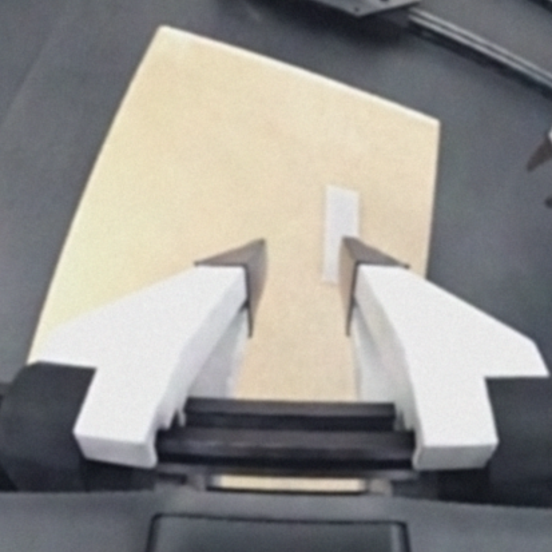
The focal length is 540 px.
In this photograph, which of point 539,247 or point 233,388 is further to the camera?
point 539,247

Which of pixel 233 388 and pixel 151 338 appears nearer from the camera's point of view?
pixel 151 338

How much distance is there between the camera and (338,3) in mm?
444

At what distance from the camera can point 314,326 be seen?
267mm

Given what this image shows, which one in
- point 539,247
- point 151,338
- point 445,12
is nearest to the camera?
point 151,338

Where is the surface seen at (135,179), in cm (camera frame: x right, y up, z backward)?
(-7.1, 4.9, -26.5)

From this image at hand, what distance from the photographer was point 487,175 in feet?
1.587

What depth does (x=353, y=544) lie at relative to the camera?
5.3 centimetres

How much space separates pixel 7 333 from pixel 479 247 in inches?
15.35

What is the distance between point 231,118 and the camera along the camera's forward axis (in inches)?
11.39

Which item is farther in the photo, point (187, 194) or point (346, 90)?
point (346, 90)

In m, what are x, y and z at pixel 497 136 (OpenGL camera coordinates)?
(0.223, 0.142, -0.503)

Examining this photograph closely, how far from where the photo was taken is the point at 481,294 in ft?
1.459

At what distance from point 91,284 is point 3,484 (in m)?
0.148

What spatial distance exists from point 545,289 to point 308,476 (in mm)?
454

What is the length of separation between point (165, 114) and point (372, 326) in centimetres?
21.1

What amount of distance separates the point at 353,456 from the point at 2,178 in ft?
1.239

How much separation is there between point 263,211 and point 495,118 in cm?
35.2

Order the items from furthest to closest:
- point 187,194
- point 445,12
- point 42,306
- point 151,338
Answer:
point 445,12
point 42,306
point 187,194
point 151,338

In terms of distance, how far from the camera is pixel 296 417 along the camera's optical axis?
0.087 m

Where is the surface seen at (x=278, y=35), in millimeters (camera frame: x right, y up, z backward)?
(1, 223, -469)

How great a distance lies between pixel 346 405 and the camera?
0.088 m

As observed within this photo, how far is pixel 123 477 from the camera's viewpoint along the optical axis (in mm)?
75
